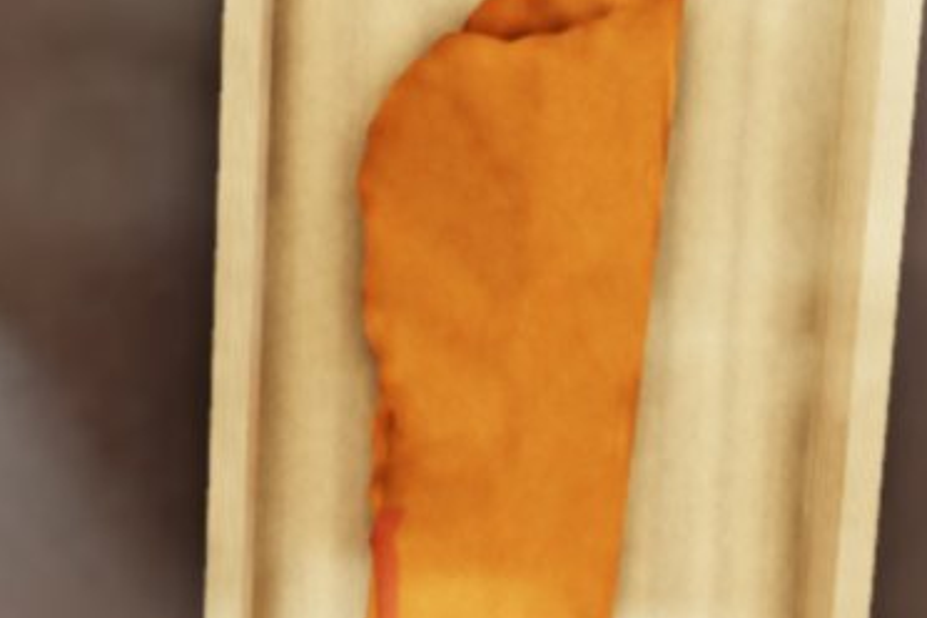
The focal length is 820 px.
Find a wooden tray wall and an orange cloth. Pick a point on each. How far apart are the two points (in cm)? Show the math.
Wooden tray wall: pixel (250, 8), depth ≈ 17.6 cm
Orange cloth: pixel (492, 245), depth ≈ 18.3 cm
Gap in the image plane ≈ 7.3 cm
Depth gap = 18.3 − 17.6 = 0.7 cm
Distance = √(gap in the image plane² + depth gap²) = √(7.3² + 0.7²) = 7.3 cm
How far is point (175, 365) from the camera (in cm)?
20.6
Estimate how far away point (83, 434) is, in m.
0.207
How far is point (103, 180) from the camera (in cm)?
20.3
